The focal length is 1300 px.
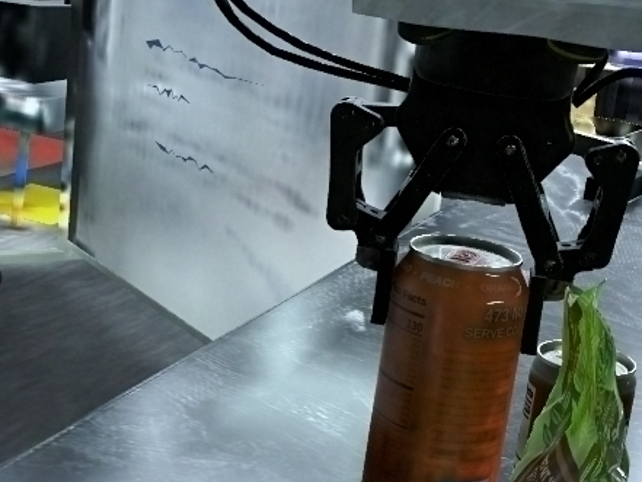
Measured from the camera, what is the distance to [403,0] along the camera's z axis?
0.498 m

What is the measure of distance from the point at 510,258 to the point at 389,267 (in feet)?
0.199

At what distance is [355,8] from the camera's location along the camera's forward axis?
504 millimetres

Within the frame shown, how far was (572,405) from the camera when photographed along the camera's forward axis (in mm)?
501

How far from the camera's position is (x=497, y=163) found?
1.953 feet

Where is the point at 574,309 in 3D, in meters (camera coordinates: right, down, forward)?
(0.101, 0.027, 0.516)

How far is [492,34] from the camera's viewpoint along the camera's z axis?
0.550m

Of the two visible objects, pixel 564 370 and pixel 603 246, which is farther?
pixel 603 246

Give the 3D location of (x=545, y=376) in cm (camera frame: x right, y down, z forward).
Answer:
(12.0, 7.2, 69.4)

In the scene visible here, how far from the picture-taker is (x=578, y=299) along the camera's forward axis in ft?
1.673

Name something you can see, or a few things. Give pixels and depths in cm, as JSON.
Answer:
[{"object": "green packet", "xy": [568, 469], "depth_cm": 46.0}]

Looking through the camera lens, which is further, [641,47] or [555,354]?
[555,354]

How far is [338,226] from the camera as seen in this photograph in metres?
0.611

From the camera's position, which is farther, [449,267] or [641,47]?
[449,267]

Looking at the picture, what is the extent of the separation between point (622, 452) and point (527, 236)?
213 mm

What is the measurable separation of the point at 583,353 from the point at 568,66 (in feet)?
0.477

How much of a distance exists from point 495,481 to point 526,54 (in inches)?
8.30

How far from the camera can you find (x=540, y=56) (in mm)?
559
